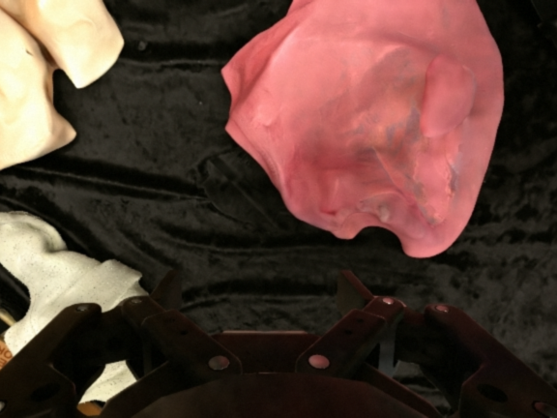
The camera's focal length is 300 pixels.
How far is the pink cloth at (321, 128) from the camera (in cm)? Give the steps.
Real size ≈ 22.2 cm
Edge pixels: (225, 128), (498, 128)
Size in the image = 498 - 225 = 273 px
Depth = focal length * real size / size in the image = 300 * 22.2 / 273 = 24.4 cm
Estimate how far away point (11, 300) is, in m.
0.32
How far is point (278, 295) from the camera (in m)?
0.32
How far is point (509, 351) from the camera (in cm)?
8.7
